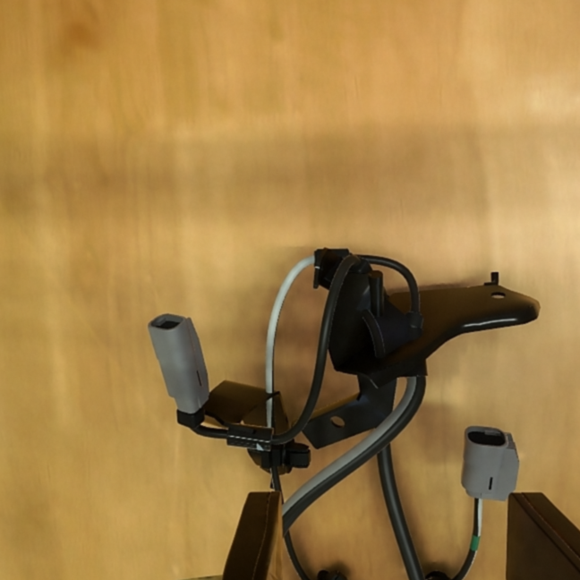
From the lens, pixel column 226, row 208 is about 11.7 in away.
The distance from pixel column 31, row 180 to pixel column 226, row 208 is 4.5 in.
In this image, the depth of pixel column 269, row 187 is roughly 11.5 in.
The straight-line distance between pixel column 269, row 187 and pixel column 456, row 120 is 4.2 in.
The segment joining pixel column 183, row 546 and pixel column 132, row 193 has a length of 8.0 in.
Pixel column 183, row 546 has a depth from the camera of 11.9 in.
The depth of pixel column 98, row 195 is 12.0 in.
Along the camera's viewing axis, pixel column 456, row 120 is 11.0 in out.
